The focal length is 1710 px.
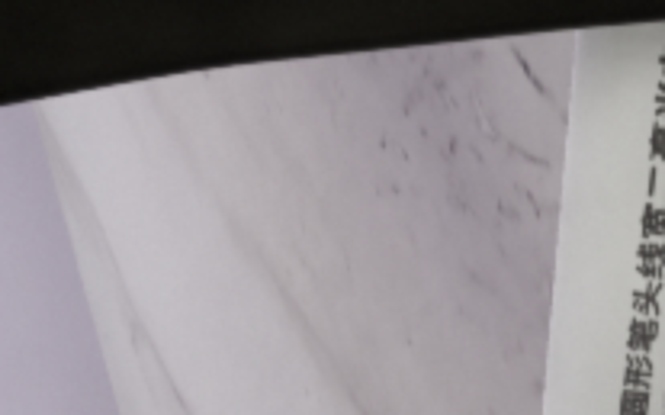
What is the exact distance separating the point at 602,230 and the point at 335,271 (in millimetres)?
256

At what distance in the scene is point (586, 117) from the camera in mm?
111

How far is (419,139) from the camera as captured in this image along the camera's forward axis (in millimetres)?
315

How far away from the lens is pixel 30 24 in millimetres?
86

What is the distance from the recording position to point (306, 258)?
0.384 metres

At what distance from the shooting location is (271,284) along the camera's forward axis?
0.409 metres

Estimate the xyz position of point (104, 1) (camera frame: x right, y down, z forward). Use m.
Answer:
(-0.011, -0.010, 0.087)

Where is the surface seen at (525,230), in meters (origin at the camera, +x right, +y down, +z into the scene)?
(0.032, 0.004, 0.284)

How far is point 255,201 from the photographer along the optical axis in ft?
1.340

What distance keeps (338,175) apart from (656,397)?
0.240 metres

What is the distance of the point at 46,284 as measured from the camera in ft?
1.935

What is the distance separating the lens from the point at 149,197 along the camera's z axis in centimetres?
49.4

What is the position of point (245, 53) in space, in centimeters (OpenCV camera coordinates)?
(-0.5, -0.8, 9.2)

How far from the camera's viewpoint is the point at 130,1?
87 mm

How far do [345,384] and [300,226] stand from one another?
0.036 meters
